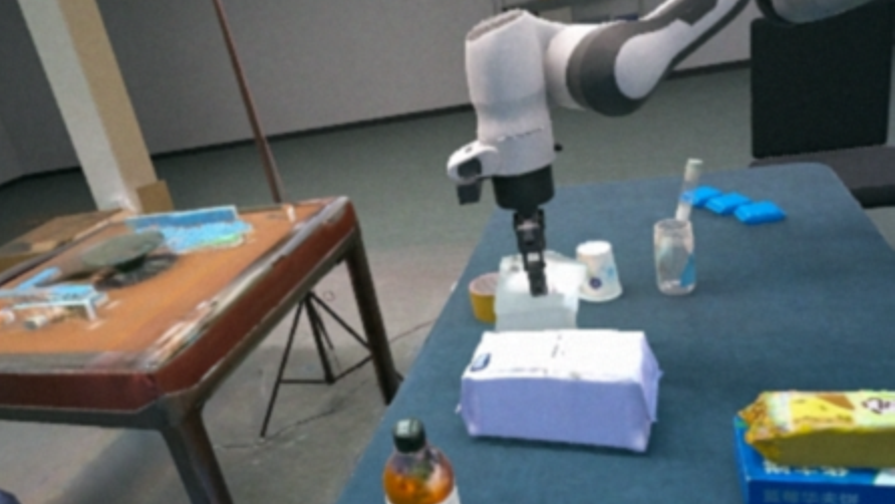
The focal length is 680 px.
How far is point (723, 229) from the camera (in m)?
1.288
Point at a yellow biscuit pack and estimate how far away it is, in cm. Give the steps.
Pixel: (783, 416)
Endpoints: (816, 391), (816, 465)
Size in the image = 465 − 391 = 74 px
True size ≈ 7.1 cm
Depth = focal length × true size / size in the image = 680 × 7.1 / 74 = 65.2 cm
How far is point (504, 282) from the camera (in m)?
0.899
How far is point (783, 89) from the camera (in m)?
2.261
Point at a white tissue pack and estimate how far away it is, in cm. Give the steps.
Pixel: (562, 380)
Endpoints: (463, 374), (657, 393)
Size in the image = √((657 − 463)² + (393 − 374)²) = 195 px
True size ≈ 22.3 cm
Depth = focal length × true size / size in the image = 680 × 22.3 / 195 = 77.8 cm
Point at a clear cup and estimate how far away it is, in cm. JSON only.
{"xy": [667, 247], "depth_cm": 106.5}
